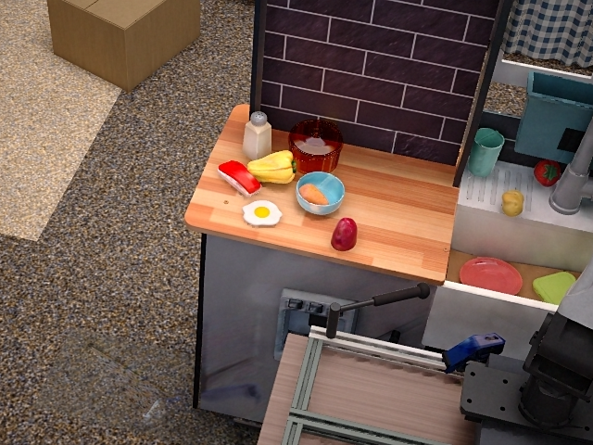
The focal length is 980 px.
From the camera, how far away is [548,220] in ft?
4.907

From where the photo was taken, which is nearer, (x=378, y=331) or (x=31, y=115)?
(x=378, y=331)

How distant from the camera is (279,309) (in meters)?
1.533

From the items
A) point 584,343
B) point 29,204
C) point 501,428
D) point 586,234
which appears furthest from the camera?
point 29,204

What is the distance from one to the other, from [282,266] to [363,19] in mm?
384

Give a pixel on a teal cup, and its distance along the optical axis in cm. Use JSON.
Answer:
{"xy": [481, 167], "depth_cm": 153.1}

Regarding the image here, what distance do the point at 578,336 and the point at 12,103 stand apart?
5.556 ft

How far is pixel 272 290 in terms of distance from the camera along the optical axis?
1525 millimetres

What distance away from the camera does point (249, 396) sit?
175.2 centimetres

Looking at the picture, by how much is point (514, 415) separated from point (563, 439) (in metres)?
0.065

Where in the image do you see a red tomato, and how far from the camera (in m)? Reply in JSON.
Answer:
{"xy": [547, 170], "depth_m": 1.527}

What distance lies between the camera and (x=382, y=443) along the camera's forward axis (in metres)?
1.186

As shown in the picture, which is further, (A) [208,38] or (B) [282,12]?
(A) [208,38]

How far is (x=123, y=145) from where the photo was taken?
231.3cm

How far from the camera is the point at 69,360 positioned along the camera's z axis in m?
1.888

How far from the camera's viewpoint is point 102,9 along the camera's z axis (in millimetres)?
2349

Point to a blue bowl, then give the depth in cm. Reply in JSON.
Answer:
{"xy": [326, 187], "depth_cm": 150.0}

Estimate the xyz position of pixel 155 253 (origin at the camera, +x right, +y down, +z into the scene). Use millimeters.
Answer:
(-302, 66, 2089)

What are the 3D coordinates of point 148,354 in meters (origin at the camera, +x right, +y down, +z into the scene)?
(-0.289, 0.258, 1.911)

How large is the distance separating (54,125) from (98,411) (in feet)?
2.671
